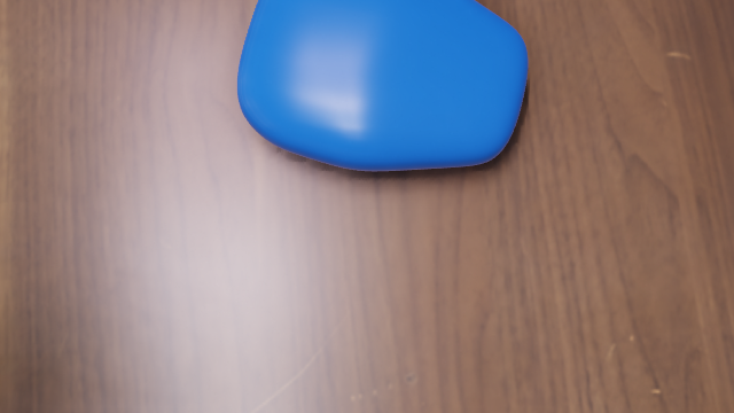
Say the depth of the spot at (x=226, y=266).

350 mm

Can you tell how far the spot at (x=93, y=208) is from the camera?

354 mm

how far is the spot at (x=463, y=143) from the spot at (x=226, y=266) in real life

107 mm

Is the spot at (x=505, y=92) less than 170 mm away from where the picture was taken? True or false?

False

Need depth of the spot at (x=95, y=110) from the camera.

363 mm

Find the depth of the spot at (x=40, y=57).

367 mm

